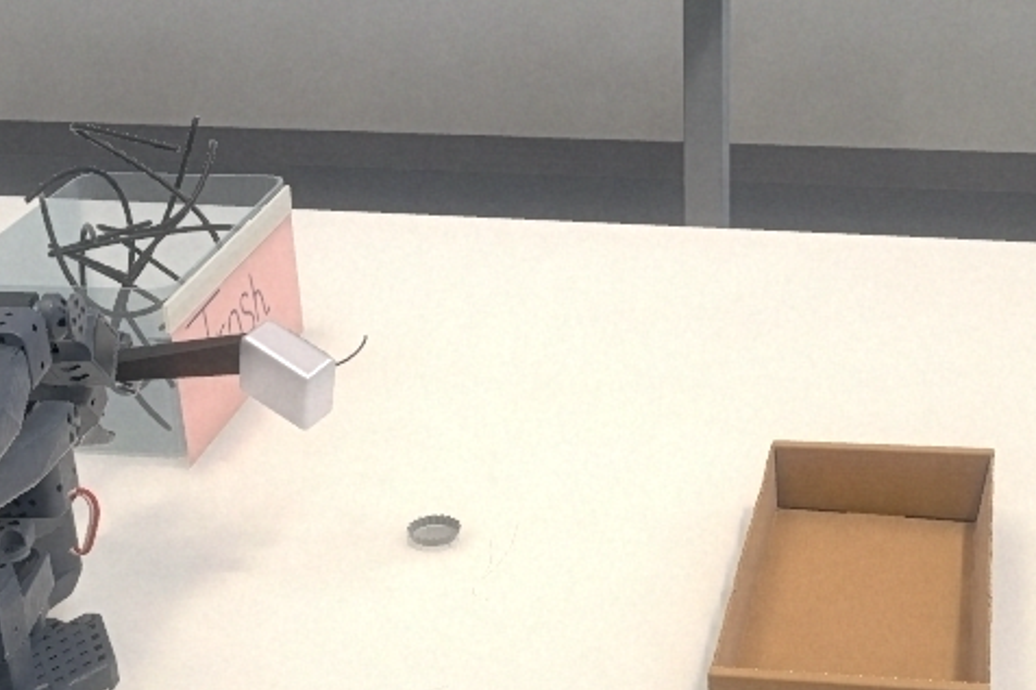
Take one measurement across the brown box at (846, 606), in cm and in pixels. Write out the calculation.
True span ~ 12.6 cm
Opposite edges: (728, 602), (992, 612)
Apparent span = sqrt((992 - 728)**2 + (612 - 602)**2) = 264 px
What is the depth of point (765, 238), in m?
1.523
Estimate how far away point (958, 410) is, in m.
1.213
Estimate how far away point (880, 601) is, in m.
0.997
